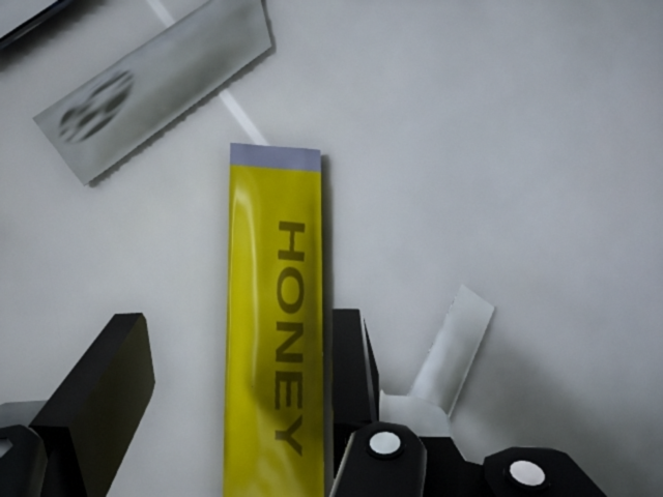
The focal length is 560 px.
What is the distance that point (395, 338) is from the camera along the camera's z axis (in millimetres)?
161

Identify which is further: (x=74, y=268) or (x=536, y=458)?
(x=74, y=268)

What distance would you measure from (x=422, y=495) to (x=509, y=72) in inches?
5.10

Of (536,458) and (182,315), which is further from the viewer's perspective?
(182,315)

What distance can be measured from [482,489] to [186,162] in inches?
4.86

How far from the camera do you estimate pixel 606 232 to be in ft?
0.53

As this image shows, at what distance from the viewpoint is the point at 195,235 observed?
0.16 meters

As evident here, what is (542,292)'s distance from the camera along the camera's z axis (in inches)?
6.34

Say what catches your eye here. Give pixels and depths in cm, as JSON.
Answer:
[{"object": "small grey packet", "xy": [211, 58], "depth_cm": 16.2}, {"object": "yellow packet", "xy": [265, 222], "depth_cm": 15.7}]

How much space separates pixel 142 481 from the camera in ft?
0.52

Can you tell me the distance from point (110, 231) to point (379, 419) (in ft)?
0.35

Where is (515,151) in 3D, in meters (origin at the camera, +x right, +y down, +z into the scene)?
(0.054, -0.028, 0.164)

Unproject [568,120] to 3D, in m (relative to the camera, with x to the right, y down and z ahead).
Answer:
(0.069, -0.038, 0.164)

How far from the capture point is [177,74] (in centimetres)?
16.1

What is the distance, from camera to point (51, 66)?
16.7 cm

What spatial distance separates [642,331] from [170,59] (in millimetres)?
157

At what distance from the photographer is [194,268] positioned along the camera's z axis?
16.3cm
